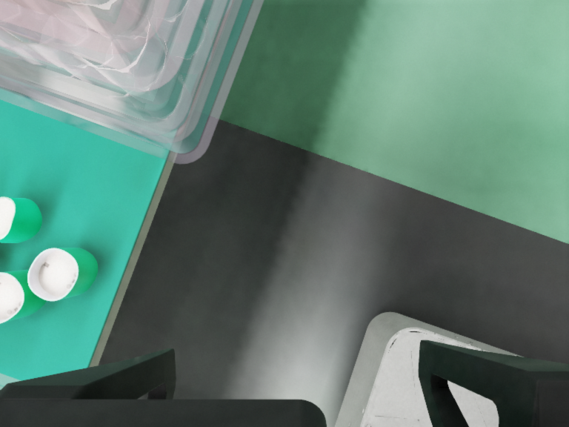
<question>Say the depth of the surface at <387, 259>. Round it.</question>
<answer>107 cm</answer>
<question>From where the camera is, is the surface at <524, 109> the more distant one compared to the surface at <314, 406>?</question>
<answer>yes</answer>
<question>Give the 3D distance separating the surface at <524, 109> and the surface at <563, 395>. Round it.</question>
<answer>113 cm</answer>
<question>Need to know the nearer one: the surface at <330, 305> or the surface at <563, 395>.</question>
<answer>the surface at <563, 395></answer>
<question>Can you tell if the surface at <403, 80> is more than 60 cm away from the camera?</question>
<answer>yes</answer>
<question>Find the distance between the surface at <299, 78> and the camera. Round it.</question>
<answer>110 cm</answer>
